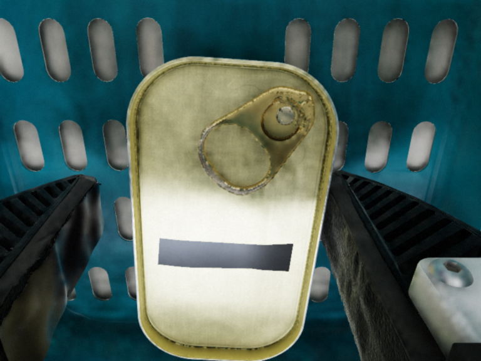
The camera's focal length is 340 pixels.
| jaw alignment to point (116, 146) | 4 cm left; 1 cm up. |
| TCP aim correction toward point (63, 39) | 6 cm left; 5 cm up. |
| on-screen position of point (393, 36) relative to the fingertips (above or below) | Above. |
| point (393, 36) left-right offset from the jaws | 7 cm right. |
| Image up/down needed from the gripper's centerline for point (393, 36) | Up. |
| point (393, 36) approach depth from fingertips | 3 cm. |
